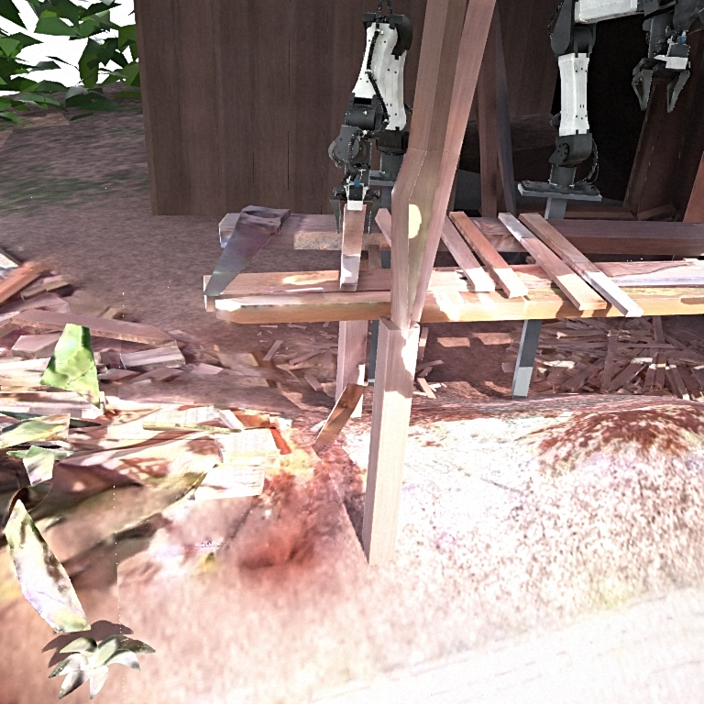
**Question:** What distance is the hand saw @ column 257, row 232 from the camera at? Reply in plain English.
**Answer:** It's 1.56 m away.

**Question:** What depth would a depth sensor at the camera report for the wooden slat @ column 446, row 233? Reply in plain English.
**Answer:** I'd say 1.60 m.

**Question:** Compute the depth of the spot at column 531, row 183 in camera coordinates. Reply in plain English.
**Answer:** The spot at column 531, row 183 sits about 1.85 m away.

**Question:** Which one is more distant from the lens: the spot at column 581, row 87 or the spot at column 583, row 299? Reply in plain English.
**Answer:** My answer is the spot at column 581, row 87.

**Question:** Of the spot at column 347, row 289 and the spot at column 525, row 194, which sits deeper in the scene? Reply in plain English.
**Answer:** The spot at column 525, row 194 is deeper.

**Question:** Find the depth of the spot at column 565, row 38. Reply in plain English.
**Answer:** Estimated at 1.68 m.

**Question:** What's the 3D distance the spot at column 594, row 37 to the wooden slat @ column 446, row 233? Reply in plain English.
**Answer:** It comes to 0.65 m.

